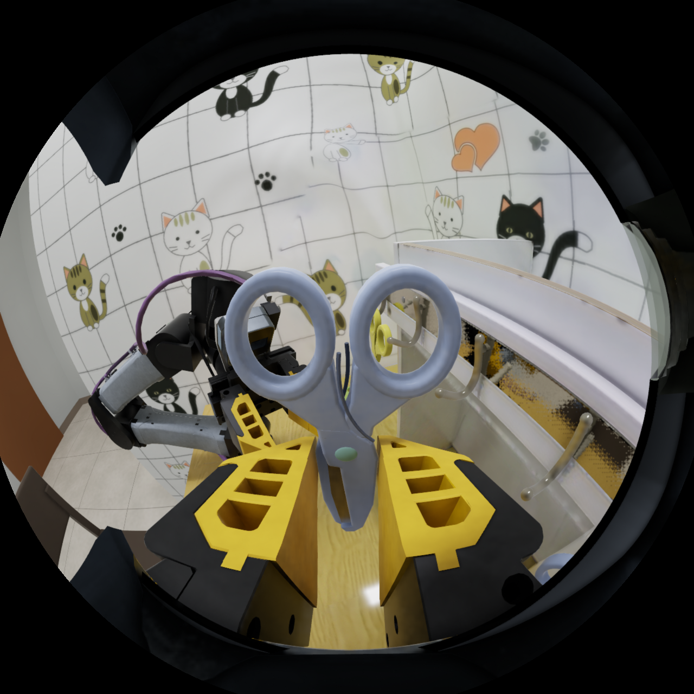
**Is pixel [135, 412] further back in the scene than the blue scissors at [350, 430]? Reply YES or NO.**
YES

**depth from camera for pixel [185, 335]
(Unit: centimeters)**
26.7 cm from the camera.

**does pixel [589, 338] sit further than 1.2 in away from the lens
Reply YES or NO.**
YES

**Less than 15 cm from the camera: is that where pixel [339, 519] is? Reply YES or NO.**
YES

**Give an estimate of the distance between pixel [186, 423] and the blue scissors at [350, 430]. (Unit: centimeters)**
39.7 cm

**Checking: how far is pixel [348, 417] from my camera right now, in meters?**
0.072 m.

